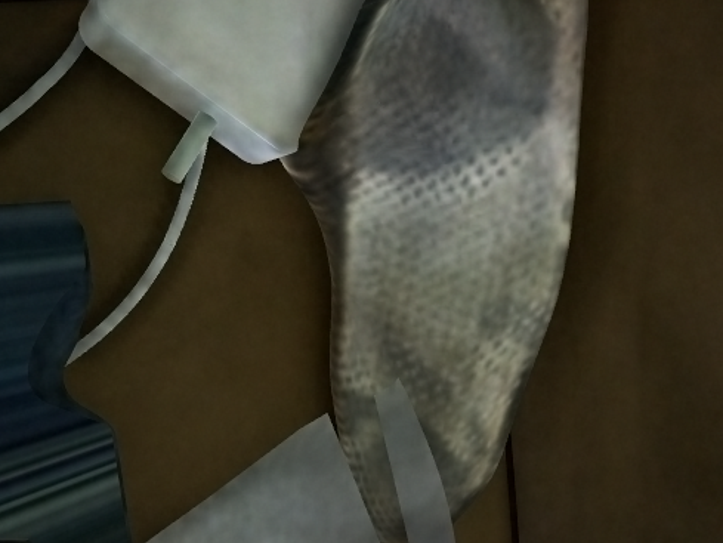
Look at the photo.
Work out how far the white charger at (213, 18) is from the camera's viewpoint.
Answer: The white charger at (213, 18) sits about 9.5 inches away.
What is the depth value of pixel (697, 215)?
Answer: Maybe 8.9 inches.
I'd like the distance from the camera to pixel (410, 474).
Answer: It's roughly 9.4 inches from the lens.
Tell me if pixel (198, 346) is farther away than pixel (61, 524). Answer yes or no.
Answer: yes
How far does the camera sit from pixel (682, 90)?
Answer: 9.0 inches, roughly.
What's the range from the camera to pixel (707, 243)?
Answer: Depth: 8.8 inches.
